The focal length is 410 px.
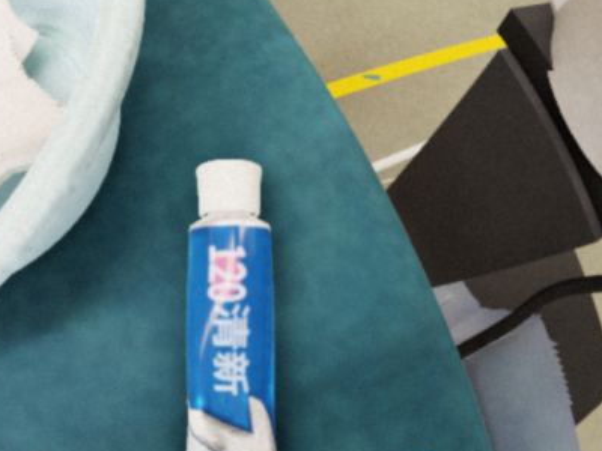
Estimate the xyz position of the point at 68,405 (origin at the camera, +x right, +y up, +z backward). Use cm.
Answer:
(-11.4, -9.3, -17.1)

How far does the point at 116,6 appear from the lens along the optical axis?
126 mm

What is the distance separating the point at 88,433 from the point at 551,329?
90.1cm

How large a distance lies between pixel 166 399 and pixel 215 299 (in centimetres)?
6.6

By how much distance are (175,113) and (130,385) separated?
0.478ft

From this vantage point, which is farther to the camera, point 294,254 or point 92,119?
point 294,254

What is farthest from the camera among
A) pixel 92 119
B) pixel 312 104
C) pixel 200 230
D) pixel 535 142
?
pixel 535 142

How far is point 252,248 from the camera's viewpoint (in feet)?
0.540

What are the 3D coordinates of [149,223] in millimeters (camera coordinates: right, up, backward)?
(-76, 1, -197)

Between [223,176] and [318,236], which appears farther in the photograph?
[318,236]

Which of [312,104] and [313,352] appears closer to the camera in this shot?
[313,352]

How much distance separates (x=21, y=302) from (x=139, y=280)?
70mm

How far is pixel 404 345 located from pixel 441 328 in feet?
0.072

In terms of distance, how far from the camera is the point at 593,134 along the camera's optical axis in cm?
20.0

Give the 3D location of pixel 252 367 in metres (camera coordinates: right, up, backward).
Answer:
(-0.018, -0.057, -0.159)

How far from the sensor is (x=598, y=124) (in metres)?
0.195

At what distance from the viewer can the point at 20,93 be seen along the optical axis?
16.9 cm

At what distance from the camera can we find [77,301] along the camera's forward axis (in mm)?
184

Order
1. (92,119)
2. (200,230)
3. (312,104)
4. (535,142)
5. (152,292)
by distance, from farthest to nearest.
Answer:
(535,142) → (312,104) → (152,292) → (200,230) → (92,119)

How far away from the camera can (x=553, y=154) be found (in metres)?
0.237

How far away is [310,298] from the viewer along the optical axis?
0.196m

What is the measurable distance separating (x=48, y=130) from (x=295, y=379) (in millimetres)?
161

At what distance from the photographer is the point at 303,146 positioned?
21.3cm
